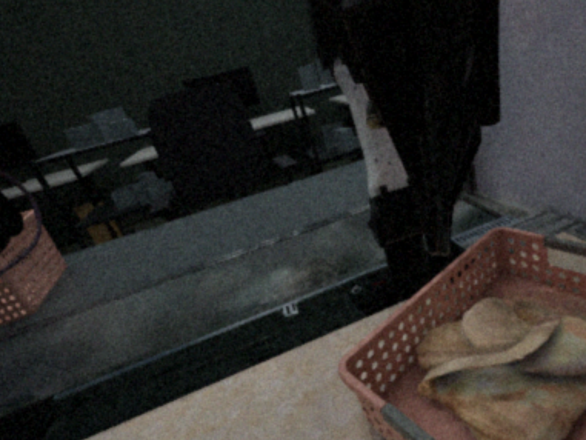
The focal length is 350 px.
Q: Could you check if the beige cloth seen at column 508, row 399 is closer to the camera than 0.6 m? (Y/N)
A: Y
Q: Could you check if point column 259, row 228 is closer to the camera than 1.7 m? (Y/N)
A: Y
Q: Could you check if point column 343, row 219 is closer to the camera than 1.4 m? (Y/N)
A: Y
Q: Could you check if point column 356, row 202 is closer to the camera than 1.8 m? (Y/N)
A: Y
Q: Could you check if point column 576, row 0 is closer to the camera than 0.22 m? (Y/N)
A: N
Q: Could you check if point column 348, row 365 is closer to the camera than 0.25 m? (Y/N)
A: N
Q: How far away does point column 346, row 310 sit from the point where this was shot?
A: 0.534 m
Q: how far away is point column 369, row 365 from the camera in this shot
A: 0.344 m
